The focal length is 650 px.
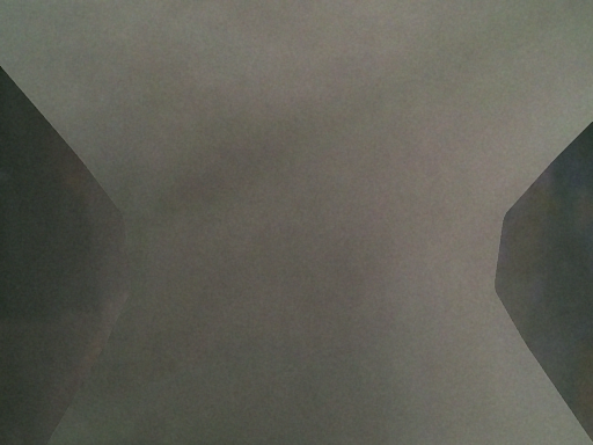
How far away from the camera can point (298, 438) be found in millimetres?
158

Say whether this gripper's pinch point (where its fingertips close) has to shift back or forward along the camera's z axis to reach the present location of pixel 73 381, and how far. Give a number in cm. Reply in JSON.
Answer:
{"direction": "back", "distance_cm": 2.0}

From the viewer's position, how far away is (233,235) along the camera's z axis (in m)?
0.167

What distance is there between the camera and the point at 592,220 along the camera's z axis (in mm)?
64

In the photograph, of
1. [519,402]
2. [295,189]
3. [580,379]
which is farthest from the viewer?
[295,189]

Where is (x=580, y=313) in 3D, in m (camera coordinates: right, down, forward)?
(0.029, 0.009, 0.066)

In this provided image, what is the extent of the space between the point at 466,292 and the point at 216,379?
2.66 inches

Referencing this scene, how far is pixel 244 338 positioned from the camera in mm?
165

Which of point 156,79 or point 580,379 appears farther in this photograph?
point 156,79

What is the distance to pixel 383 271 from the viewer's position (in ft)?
0.497

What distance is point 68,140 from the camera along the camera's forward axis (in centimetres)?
18.9

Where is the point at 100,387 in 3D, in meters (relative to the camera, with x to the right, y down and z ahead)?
(-0.055, 0.046, 0.181)

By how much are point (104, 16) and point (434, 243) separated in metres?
0.113

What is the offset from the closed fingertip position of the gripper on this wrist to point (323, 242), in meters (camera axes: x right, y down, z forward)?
(0.004, 0.001, 0.066)

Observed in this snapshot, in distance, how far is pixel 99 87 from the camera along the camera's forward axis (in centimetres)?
18.5

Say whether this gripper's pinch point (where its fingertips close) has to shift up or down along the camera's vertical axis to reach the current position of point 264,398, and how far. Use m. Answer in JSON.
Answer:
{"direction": "down", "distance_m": 0.040}

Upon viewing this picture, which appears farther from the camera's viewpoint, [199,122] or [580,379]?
[199,122]

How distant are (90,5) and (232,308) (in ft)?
0.318

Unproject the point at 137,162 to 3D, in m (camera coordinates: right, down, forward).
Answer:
(-0.044, -0.016, 0.179)

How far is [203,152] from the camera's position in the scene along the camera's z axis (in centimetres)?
17.1

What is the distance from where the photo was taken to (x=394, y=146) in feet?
0.497

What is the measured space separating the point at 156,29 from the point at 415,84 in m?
0.074

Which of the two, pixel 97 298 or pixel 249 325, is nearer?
pixel 97 298

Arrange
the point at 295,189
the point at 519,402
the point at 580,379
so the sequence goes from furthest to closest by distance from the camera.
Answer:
the point at 295,189, the point at 519,402, the point at 580,379

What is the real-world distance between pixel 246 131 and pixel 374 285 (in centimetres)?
5.1

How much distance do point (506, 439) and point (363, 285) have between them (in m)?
0.045

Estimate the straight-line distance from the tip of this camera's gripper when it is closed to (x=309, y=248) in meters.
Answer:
0.068
